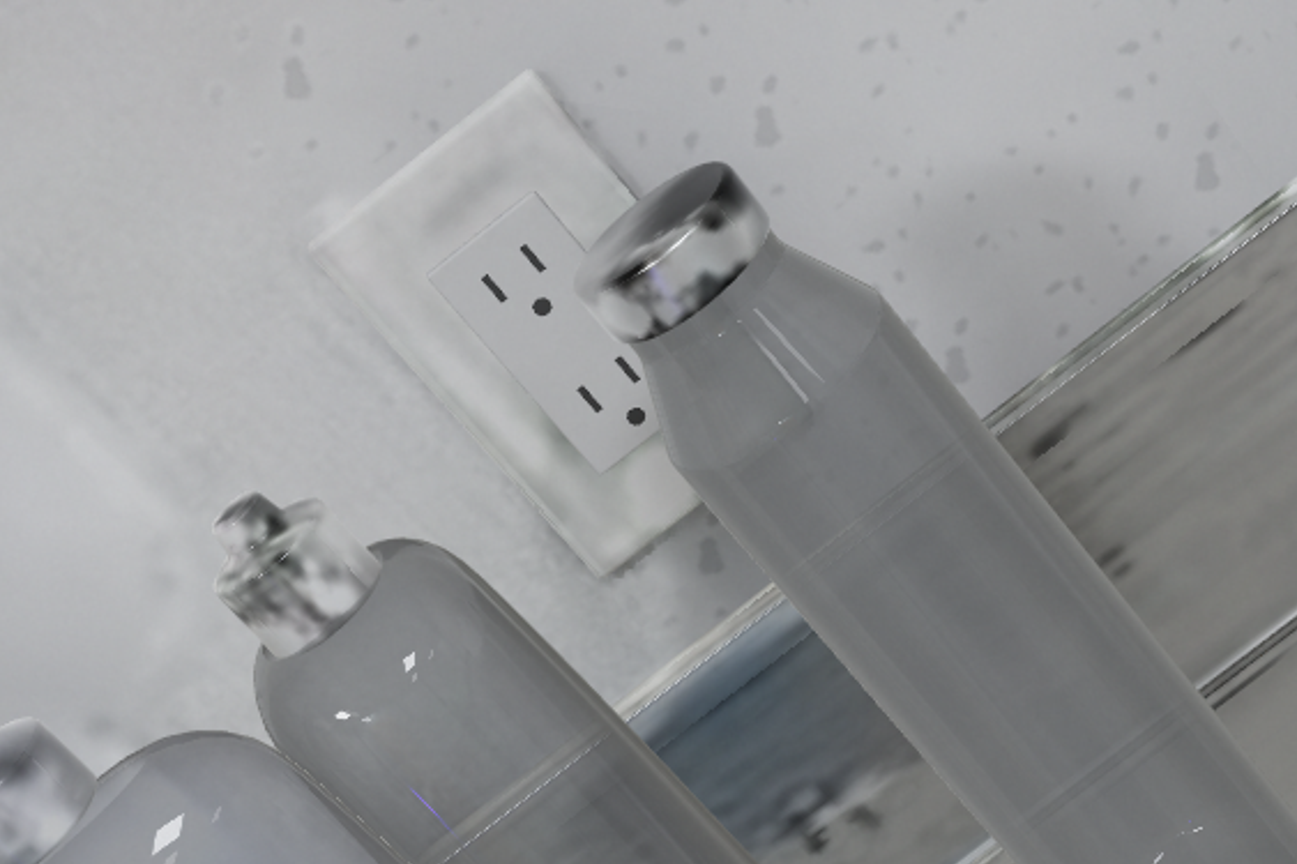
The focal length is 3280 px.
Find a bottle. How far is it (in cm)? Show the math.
Location: (795, 411)
Edges: (839, 658), (1038, 492)
Apparent span = sqrt((1038 - 839)^2 + (658 - 492)^2) = 259 px
True span ≈ 5.9 cm
Depth = focal length * true span / apparent span = 3280 * 5.9 / 259 = 74.7 cm
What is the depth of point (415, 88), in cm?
78.5
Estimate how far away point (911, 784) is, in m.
0.874
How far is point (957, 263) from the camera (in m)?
0.828
